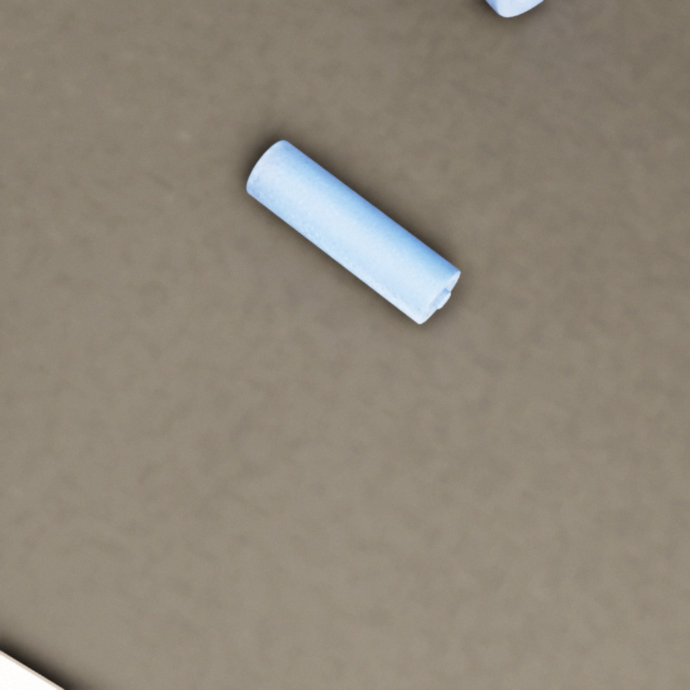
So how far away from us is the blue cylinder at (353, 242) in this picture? The camera sees the blue cylinder at (353, 242) at a depth of 0.247 metres.
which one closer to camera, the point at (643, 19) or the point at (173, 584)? For the point at (643, 19) versus the point at (173, 584), closer to the camera is the point at (173, 584).
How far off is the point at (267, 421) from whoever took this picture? Relative to the camera, the point at (267, 421) sits at a depth of 0.250 metres.
